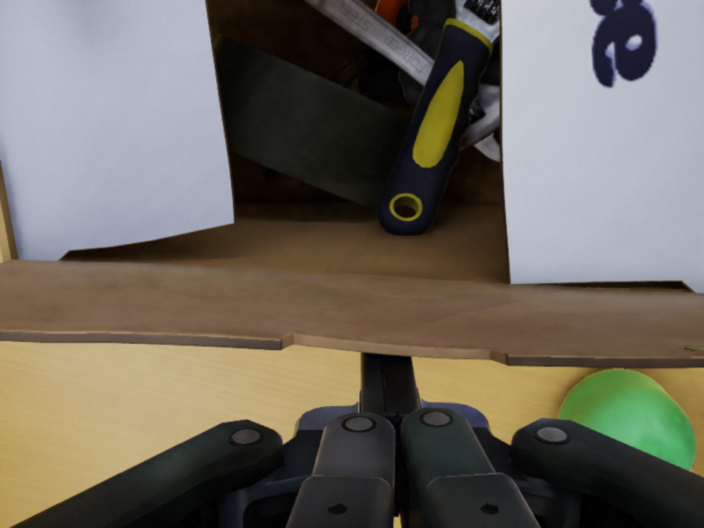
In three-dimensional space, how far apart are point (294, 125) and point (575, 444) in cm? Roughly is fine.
Roughly 24 centimeters

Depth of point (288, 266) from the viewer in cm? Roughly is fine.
Roughly 25 centimeters

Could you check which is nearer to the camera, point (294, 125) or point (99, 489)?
Point (99, 489)

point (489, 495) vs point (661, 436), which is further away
Point (661, 436)

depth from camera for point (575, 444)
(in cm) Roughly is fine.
Roughly 11 centimeters

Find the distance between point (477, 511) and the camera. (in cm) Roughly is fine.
Roughly 9 centimeters

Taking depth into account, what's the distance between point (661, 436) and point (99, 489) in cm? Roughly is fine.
Roughly 40 centimeters

